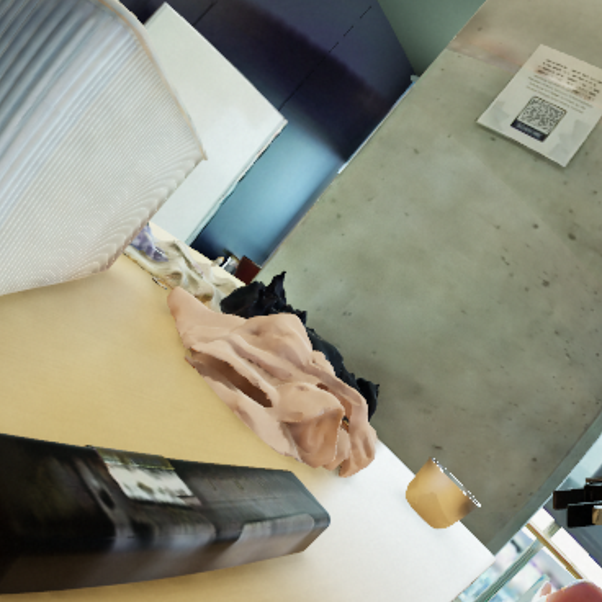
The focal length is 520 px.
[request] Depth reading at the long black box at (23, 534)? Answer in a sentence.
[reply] The camera is separated from the long black box at (23, 534) by 10.2 cm.
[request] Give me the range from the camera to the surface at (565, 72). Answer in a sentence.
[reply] The depth of the surface at (565, 72) is 95.9 cm.
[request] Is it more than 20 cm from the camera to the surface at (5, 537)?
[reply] no
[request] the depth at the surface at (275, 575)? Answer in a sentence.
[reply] In this image, the depth of the surface at (275, 575) is roughly 22.7 cm.
